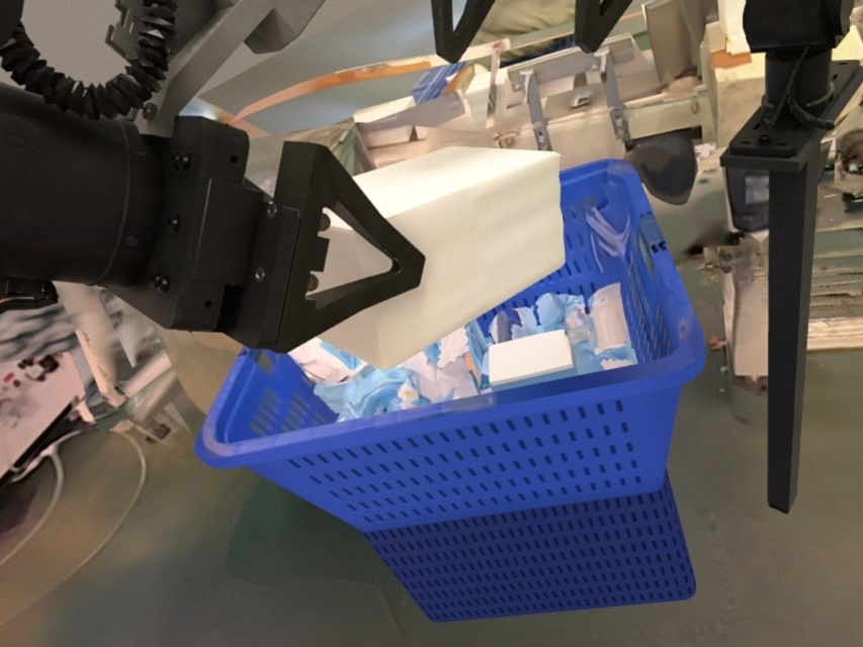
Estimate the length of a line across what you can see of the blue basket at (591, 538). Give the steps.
True span ≈ 56.1 cm
Edge pixels: (404, 589), (682, 532)
Span in pixels = √((682 - 404)² + (589 - 532)²) = 284 px
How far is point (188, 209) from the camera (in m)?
0.17
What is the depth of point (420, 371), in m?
1.00
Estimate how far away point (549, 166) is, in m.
0.29
